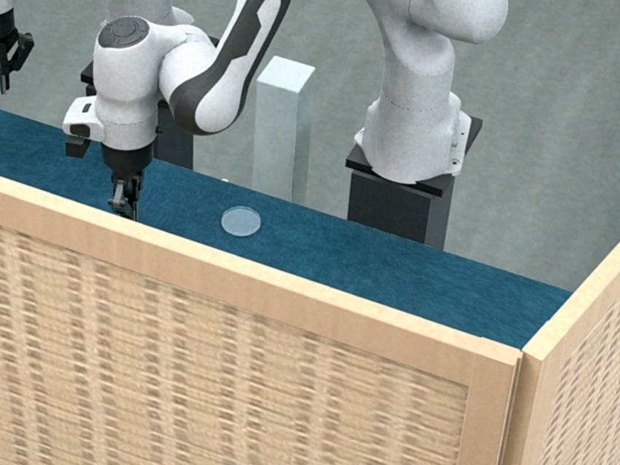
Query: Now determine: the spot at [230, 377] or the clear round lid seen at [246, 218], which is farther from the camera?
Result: The clear round lid seen at [246, 218].
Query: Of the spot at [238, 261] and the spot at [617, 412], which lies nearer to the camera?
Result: The spot at [238, 261].
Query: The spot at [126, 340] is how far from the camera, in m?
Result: Approximately 1.15 metres.
